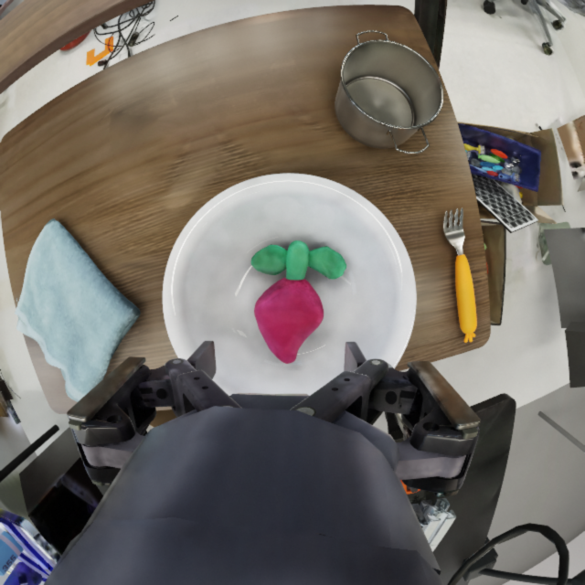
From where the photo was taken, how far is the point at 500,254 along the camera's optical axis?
28.47 inches

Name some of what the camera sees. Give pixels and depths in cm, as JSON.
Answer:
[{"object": "stainless steel pot", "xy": [398, 93], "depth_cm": 26.6}, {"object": "light blue folded towel", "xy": [83, 303], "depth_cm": 27.8}, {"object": "beetroot plushie", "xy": [281, 316], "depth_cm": 25.6}, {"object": "orange handled fork", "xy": [469, 311], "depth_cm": 28.4}]

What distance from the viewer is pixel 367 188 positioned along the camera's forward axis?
28.5cm

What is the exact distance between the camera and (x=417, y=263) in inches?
11.67

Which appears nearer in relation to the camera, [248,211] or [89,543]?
[89,543]

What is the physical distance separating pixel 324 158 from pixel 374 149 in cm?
5.3

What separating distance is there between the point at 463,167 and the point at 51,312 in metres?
0.52

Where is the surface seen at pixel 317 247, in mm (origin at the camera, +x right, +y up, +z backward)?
(24, 44, -288)

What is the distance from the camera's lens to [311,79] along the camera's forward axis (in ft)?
0.87

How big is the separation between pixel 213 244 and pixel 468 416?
0.23m

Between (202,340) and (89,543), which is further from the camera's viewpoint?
(202,340)

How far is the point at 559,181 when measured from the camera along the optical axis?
25.79 inches

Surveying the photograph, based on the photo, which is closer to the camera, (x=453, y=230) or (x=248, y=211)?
(x=248, y=211)

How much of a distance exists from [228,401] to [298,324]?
16.7cm

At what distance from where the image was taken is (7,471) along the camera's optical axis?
0.69 meters

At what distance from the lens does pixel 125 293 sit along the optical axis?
12.04 inches

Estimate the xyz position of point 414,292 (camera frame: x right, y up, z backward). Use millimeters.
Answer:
(99, 0, -230)

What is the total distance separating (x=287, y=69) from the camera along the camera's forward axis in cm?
26.4
